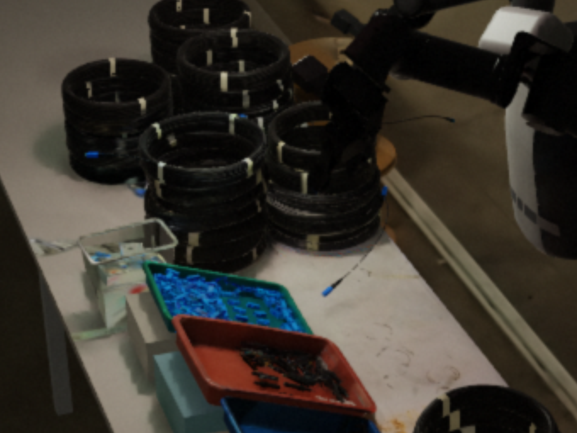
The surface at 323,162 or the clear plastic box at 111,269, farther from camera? the clear plastic box at 111,269
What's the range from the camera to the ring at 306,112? 3.80 m
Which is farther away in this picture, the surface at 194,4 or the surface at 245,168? the surface at 194,4
